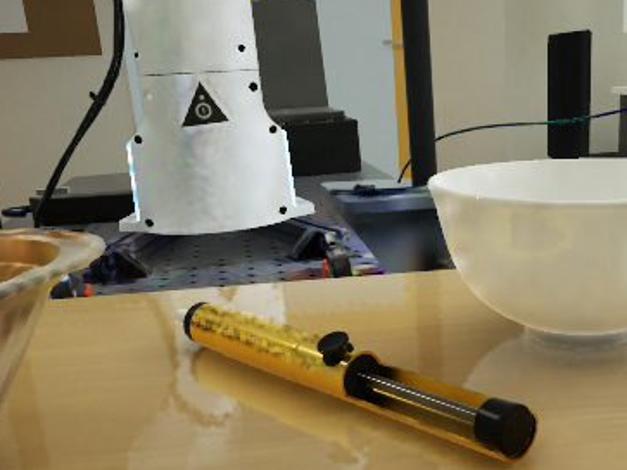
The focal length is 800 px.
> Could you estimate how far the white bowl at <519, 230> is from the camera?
Roughly 27.3 centimeters.
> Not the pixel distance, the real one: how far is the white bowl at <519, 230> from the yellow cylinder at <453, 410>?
Roughly 7.2 centimeters.
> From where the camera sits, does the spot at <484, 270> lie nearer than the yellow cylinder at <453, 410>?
No.
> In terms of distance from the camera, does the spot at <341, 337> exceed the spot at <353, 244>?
No.
